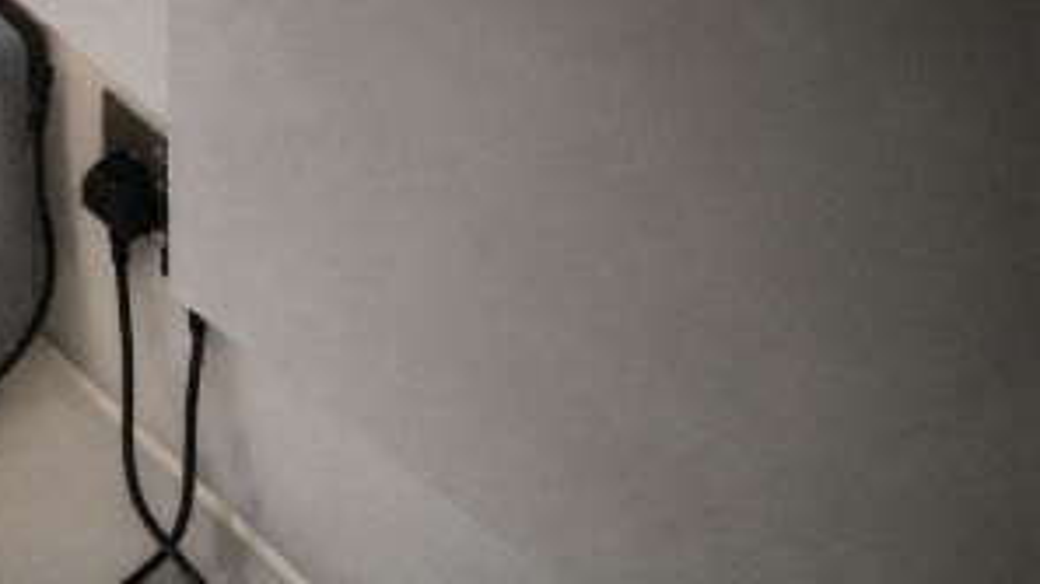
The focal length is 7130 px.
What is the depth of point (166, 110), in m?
3.547
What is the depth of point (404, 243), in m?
3.264
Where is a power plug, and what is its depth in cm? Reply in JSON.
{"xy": [117, 197], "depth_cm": 420.8}
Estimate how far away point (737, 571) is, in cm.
316.0
